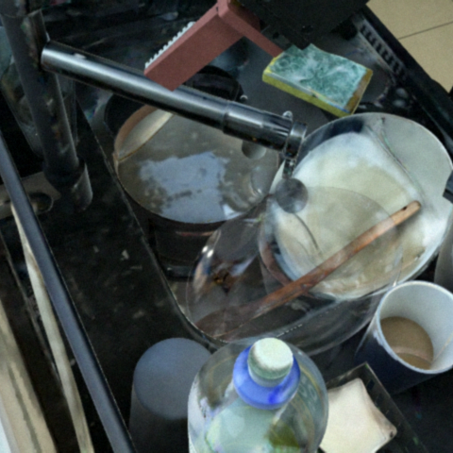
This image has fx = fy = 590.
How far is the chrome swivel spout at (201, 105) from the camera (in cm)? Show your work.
Real size ≈ 16.3 cm
Edges: (70, 46), (299, 150)
Size in the image = √((299 - 70)² + (150 - 46)²) = 252 px
Distance = focal length · real size / size in the image = 590 · 16.3 / 252 = 38.2 cm
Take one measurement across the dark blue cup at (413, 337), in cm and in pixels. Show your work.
Real size ≈ 7.3 cm
Edges: (377, 308), (451, 368)
Size in the image = √((451 - 377)² + (368 - 308)²) = 95 px
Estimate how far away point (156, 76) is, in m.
0.321
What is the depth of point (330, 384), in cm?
42.8
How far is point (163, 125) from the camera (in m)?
0.752
